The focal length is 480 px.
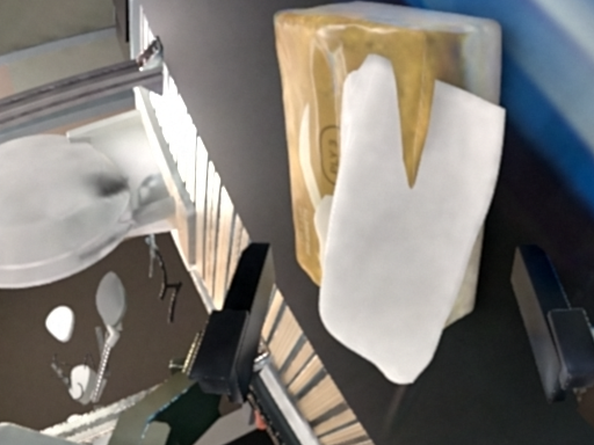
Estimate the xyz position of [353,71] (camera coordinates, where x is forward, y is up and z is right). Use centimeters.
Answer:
(16.0, 5.3, 1.9)

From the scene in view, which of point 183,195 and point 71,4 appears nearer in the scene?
point 183,195

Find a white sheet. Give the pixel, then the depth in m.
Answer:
(374, 264), 0.173 m

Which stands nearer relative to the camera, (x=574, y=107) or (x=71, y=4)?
(x=574, y=107)

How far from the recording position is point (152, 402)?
4.16 inches

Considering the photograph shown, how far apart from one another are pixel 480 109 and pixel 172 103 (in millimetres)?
585

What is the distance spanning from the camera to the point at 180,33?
0.514 m

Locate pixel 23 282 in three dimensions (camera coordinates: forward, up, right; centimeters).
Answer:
(60.5, -9.0, -39.3)

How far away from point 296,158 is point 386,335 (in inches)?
3.65

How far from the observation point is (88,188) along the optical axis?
0.701 meters

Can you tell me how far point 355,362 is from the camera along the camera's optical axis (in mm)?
376

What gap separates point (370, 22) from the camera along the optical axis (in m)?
0.148

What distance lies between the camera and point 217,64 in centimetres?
42.9

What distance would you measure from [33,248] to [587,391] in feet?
2.248

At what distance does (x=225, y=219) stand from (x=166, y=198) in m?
0.215

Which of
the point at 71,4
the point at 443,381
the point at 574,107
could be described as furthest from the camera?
the point at 71,4

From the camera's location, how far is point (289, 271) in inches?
17.10

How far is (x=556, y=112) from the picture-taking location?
0.144 metres
